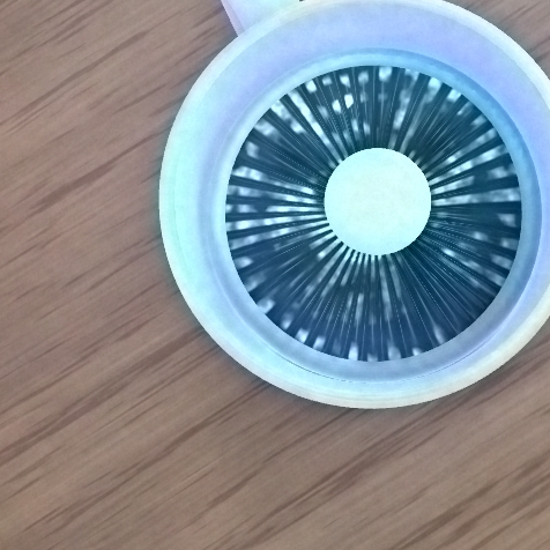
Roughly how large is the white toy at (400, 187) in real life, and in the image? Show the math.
Actual span ~ 4.4 cm
Edge pixels: (255, 333), (492, 97)
Span in the image = sqrt((492 - 255)**2 + (333 - 97)**2) = 334 px
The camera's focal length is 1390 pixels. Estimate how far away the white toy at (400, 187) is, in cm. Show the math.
Depth = focal length * actual span / span in the image = 1390 * 4.4 / 334 = 18.3 cm
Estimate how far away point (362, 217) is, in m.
0.166
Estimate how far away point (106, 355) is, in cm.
21.2
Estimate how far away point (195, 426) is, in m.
0.209
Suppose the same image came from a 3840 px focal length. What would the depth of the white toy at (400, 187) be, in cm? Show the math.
Depth = focal length * actual span / span in the image = 3840 * 4.4 / 334 = 50.6 cm
